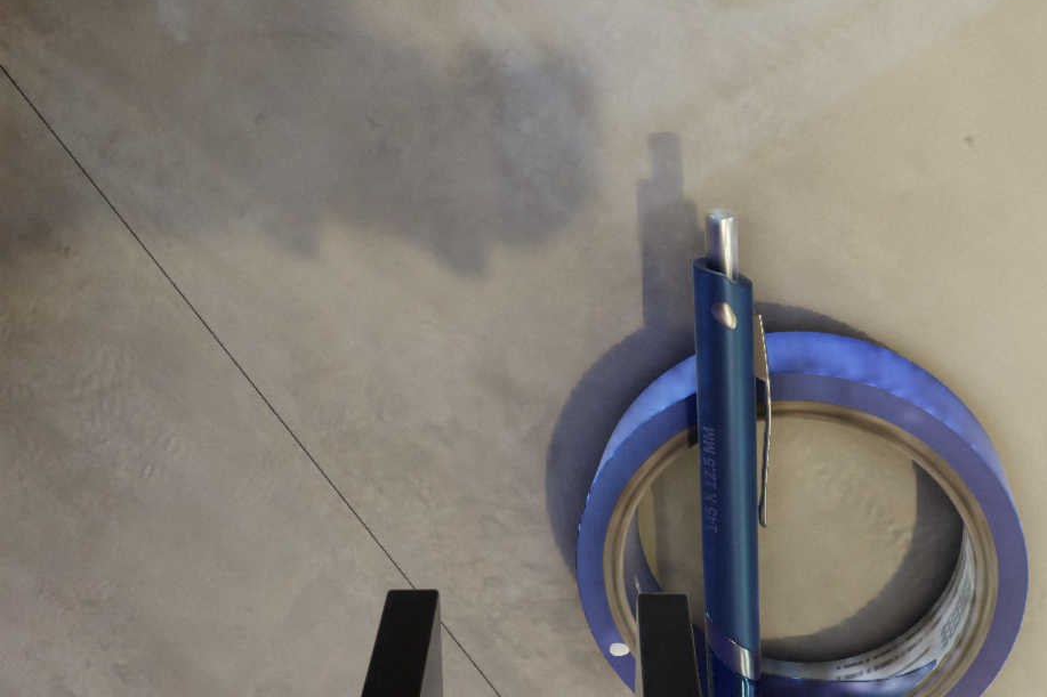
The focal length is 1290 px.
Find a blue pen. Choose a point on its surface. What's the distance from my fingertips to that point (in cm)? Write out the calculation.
Where the fingertips would meet: pixel (539, 649), depth ≈ 18.2 cm
Blue pen: pixel (733, 369), depth ≈ 24.8 cm
Ahead = object depth - fingertip depth = 24.8 - 18.2 = 6.6 cm
Right of the fingertips ≈ 3.5 cm
Down from the fingertips ≈ -3.8 cm
Distance = √(ahead² + right² + down²) = √(6.6² + 3.5² + (-3.8)²) = 8.4 cm
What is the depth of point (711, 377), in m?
0.250
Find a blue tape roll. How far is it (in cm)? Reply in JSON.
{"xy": [932, 663], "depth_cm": 28.0}
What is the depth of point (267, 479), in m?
0.319
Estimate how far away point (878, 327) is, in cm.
27.8
